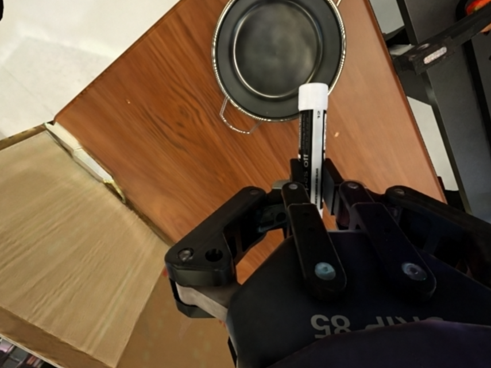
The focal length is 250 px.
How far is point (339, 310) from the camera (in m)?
0.068
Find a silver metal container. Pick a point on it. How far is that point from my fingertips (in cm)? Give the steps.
Where the fingertips would meet: at (309, 170), depth ≈ 17.0 cm
Silver metal container: at (275, 43), depth ≈ 23.1 cm
Ahead = object depth − fingertip depth = 23.1 − 17.0 = 6.1 cm
Right of the fingertips ≈ -1.9 cm
Down from the fingertips ≈ -12.0 cm
Distance = √(ahead² + right² + down²) = √(6.1² + (-1.9)² + (-12.0)²) = 13.6 cm
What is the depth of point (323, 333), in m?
0.063
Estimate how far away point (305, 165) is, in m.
0.156
